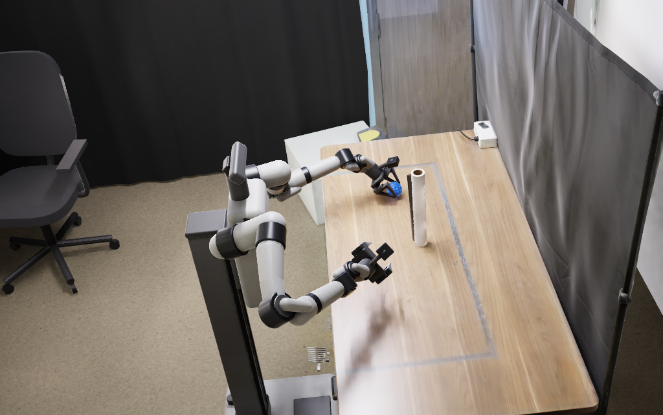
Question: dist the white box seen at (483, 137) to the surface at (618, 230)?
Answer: Going straight from the white box seen at (483, 137) to the surface at (618, 230) covers 3.9 ft.

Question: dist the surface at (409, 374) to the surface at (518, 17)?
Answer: Going straight from the surface at (409, 374) to the surface at (518, 17) covers 4.1 ft.

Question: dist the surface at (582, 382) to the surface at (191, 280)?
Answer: Going straight from the surface at (582, 382) to the surface at (191, 280) covers 7.7 ft.

